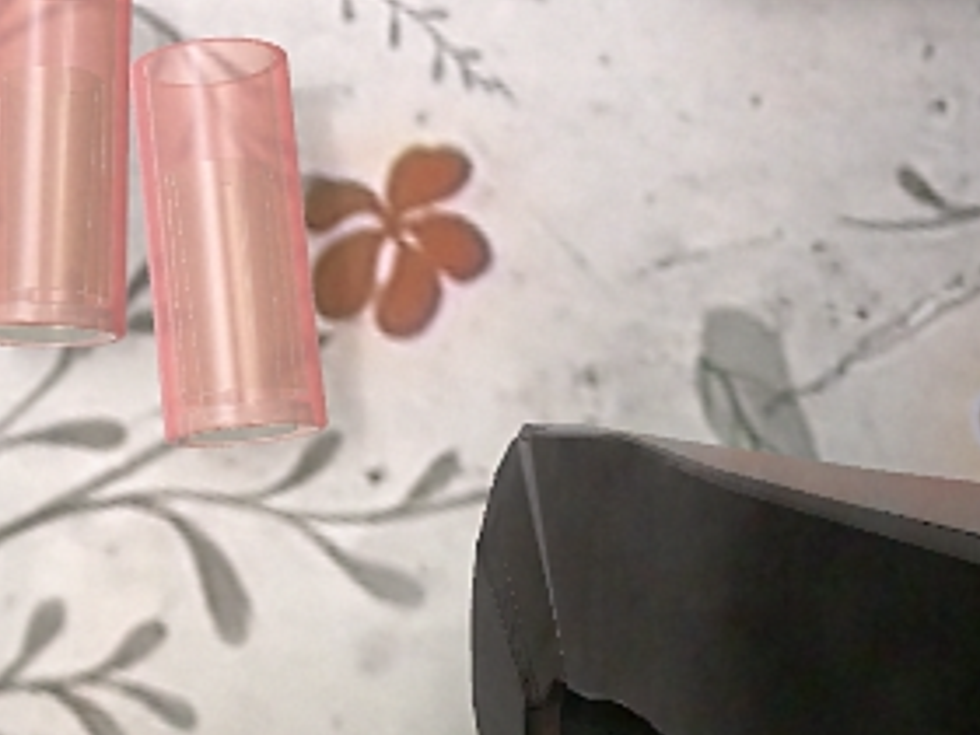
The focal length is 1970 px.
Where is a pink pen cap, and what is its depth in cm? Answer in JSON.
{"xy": [201, 281], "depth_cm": 17.3}
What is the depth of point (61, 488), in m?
0.186
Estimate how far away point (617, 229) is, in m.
0.185
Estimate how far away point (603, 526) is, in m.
0.077
